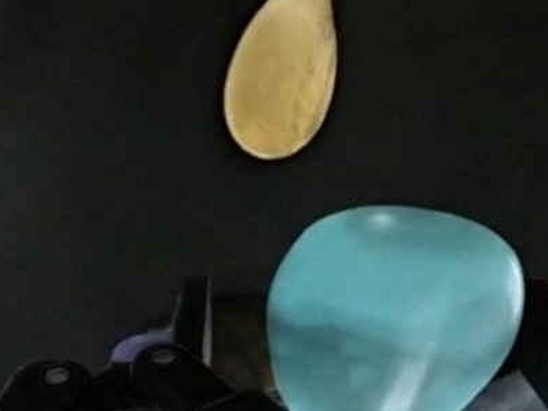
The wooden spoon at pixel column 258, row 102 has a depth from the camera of 35.9 centimetres.
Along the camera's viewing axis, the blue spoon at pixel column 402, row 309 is 12.8 centimetres out.
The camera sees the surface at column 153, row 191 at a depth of 35.6 centimetres.
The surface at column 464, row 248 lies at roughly 12.4 centimetres from the camera.
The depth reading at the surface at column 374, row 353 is 13.4 centimetres.
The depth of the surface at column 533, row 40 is 41.1 centimetres.
